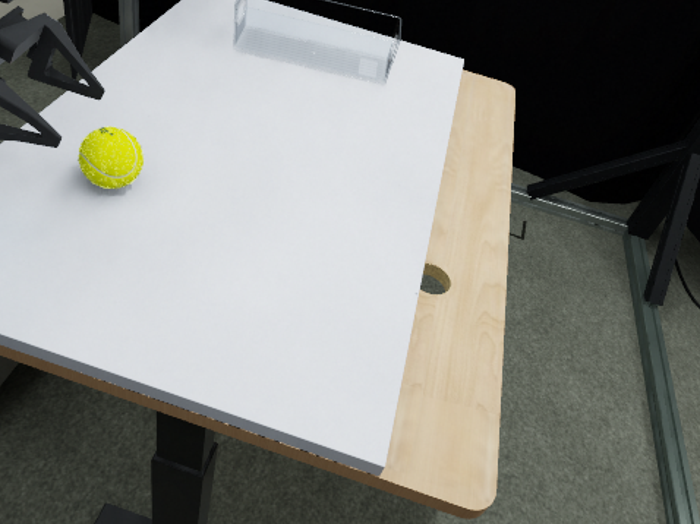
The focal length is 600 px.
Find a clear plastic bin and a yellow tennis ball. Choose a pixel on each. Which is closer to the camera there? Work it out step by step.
Clear plastic bin: pixel (322, 44), depth ≈ 91.7 cm
Yellow tennis ball: pixel (104, 150), depth ≈ 61.8 cm
Comparison: 61.8 < 91.7
Answer: yellow tennis ball
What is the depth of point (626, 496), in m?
1.264
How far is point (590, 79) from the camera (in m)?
1.843
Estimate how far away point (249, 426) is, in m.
0.500
